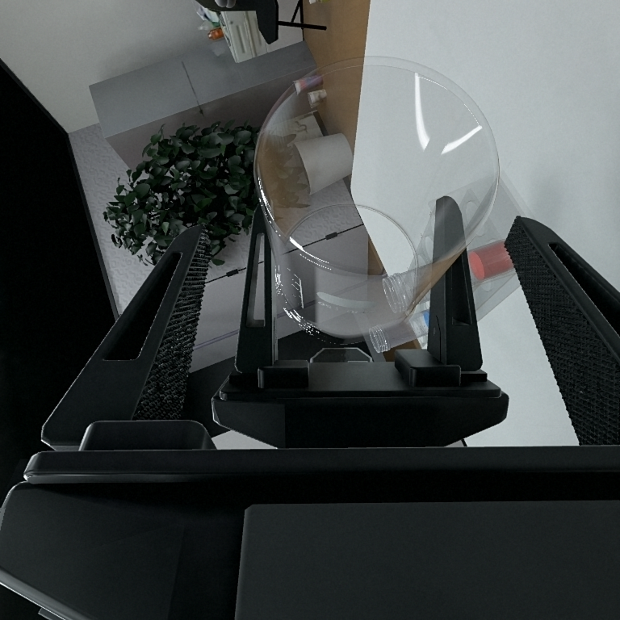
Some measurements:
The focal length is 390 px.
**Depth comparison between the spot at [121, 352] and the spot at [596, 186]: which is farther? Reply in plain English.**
I'd go with the spot at [596, 186].

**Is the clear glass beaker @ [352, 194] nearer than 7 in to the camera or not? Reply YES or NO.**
YES

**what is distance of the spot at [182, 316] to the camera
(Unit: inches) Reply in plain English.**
I'd estimate 4.0 in.

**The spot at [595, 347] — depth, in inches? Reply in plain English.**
Looks like 3.4 in.

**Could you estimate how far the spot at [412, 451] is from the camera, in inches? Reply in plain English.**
The spot at [412, 451] sits about 2.2 in away.

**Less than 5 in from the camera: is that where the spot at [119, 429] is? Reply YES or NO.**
YES

